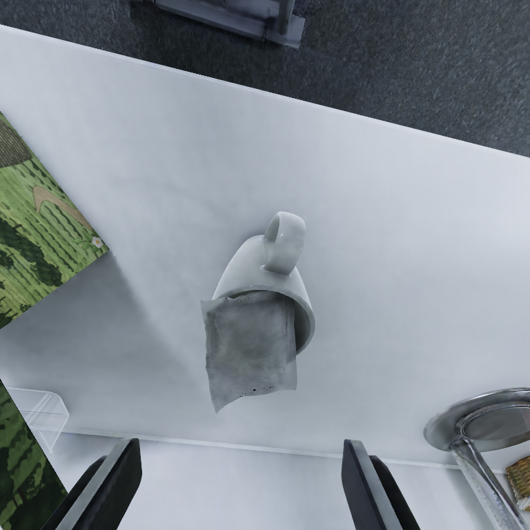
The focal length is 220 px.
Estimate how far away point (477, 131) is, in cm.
94.2
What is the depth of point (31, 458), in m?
0.129
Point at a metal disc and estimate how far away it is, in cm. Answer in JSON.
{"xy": [476, 425], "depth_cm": 38.2}
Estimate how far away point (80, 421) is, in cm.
41.0
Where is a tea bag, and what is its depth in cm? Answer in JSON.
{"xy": [238, 344], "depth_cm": 13.4}
